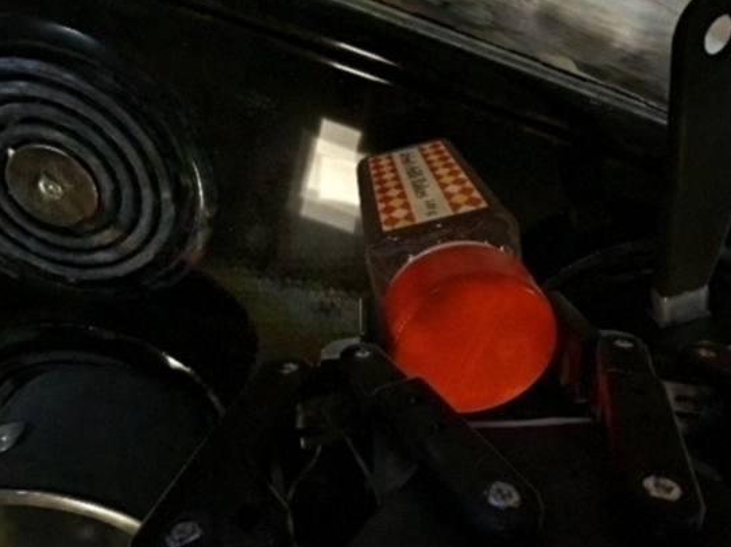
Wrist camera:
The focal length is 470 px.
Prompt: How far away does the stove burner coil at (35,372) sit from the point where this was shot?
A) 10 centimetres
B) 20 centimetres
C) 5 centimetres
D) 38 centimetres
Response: D)

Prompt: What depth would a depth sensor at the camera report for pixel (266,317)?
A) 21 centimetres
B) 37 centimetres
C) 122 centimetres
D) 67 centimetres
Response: B)

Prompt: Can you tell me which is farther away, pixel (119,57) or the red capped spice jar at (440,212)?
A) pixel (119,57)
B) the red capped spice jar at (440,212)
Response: A)

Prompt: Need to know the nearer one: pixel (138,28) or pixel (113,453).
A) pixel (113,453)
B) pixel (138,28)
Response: B)

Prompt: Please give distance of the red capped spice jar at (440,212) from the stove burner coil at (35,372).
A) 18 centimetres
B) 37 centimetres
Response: B)

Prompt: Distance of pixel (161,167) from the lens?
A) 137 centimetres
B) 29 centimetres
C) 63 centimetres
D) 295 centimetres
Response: B)

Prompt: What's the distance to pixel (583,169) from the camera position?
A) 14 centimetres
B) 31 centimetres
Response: B)

